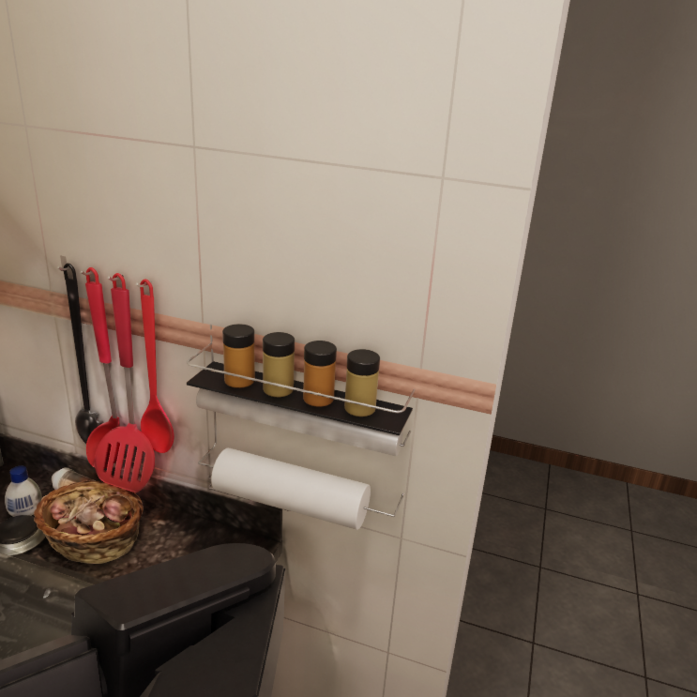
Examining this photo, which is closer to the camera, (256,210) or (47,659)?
(47,659)

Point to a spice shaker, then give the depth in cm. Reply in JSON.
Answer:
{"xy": [235, 364], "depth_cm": 84.6}

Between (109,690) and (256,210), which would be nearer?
(109,690)

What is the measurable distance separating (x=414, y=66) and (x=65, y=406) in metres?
0.813

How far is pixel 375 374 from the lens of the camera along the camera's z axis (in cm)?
79.3

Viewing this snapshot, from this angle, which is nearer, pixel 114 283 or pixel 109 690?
pixel 109 690

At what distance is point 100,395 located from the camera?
1.047 meters

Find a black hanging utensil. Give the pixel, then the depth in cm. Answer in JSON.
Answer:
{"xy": [83, 423], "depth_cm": 107.7}

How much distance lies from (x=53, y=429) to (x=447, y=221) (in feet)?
2.665

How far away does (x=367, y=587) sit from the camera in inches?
39.68

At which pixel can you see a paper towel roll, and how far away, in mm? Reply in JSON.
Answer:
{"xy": [341, 493], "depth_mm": 861}

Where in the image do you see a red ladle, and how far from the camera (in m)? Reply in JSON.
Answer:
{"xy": [96, 316], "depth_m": 0.960}

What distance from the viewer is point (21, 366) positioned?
108.7 cm

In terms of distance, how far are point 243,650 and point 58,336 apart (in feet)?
2.369

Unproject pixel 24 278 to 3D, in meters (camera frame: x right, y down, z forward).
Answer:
(-0.512, -0.113, 1.000)

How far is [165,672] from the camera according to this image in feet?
1.458

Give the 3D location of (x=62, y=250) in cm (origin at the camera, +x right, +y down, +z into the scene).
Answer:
(-43.1, -15.0, 94.9)

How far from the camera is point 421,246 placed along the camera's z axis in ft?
2.438

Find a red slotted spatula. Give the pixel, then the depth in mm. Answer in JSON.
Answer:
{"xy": [123, 304], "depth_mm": 929}

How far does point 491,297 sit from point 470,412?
6.44 inches

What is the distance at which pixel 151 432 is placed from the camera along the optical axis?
1026 mm

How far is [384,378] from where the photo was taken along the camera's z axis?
0.836m
